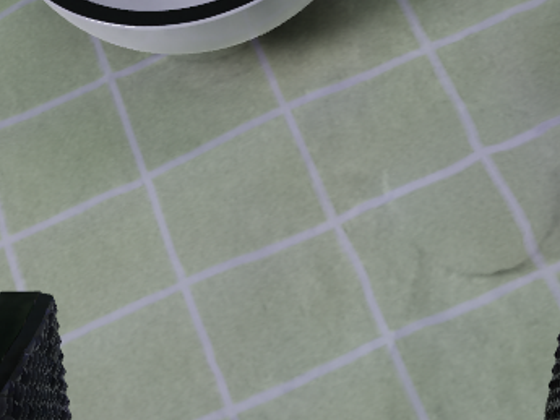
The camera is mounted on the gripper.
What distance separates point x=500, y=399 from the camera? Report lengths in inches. It's about 12.1 in away.
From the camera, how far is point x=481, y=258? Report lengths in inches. I'd estimate 12.7 in.
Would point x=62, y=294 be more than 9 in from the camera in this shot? yes
